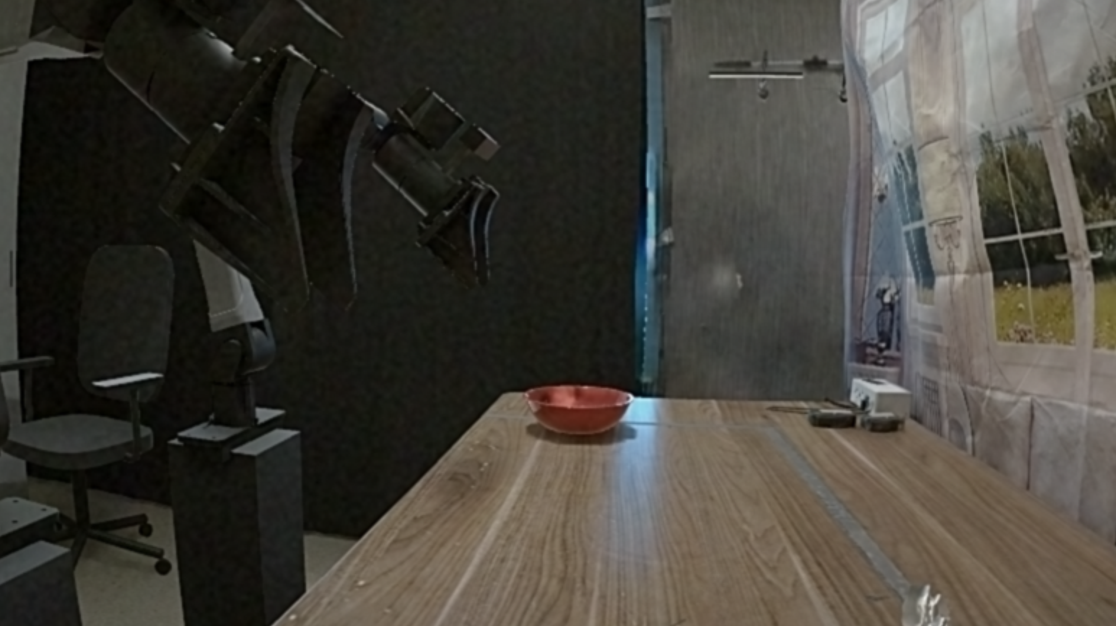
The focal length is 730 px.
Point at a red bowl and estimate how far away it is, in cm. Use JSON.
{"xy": [582, 410], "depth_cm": 99.7}
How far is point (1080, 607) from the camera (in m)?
0.380
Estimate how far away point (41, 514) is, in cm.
56.3
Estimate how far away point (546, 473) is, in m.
0.850
